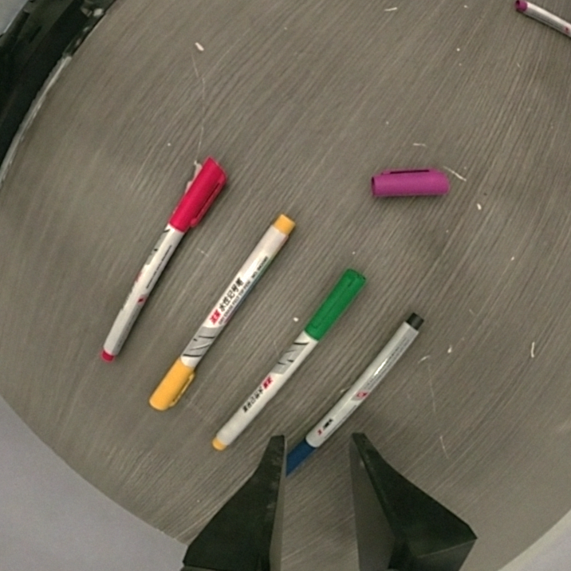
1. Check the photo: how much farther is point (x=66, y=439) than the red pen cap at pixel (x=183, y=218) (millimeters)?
Around 54 millimeters, I think.
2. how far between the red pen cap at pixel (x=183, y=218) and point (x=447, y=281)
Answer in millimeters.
It's about 151 millimeters.
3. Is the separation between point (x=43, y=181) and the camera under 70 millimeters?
no
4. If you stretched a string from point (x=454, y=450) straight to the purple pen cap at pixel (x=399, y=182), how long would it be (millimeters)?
Roughly 194 millimeters.
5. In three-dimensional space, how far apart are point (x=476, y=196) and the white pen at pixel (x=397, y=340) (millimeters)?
Looks like 95 millimeters.
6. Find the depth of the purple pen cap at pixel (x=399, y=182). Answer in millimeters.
It's roughly 144 millimeters from the lens.
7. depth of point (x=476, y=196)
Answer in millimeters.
About 154 millimeters from the camera.
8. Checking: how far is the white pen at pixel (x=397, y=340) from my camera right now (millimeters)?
163 millimeters or so.
